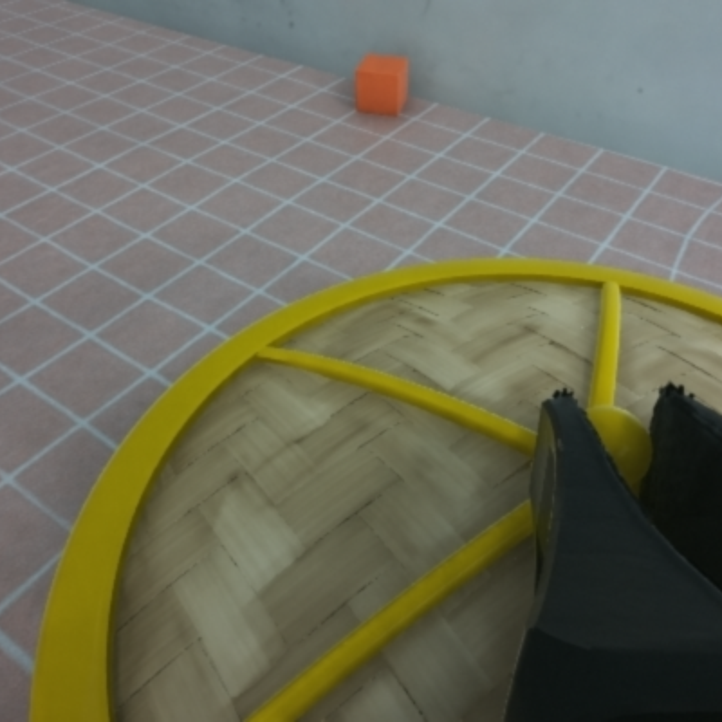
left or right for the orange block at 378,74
From what I can see, left.
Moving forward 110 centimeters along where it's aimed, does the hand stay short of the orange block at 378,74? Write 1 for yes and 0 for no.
0
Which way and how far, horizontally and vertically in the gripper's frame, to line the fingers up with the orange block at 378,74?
It's 4.0 centimeters left and 3.0 centimeters up in the gripper's frame.
